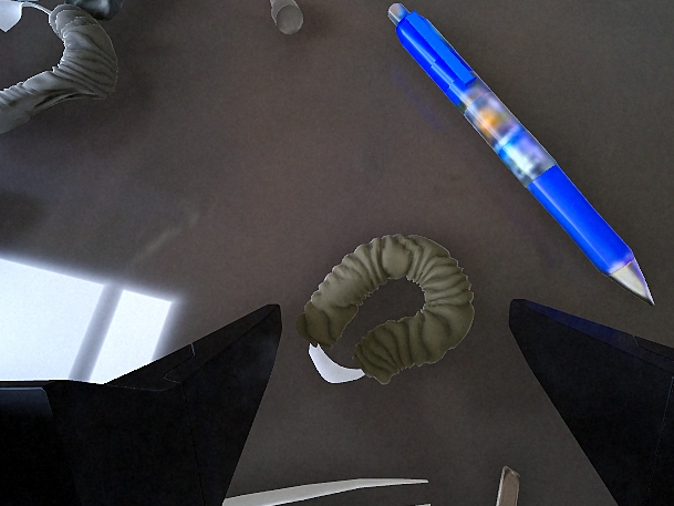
gripper centering move for the blue pen: right: 54 millimetres and up: 45 millimetres
Euclidean distance to point x=298, y=22 from fingertips: 131 millimetres
range to the blue pen: 117 millimetres
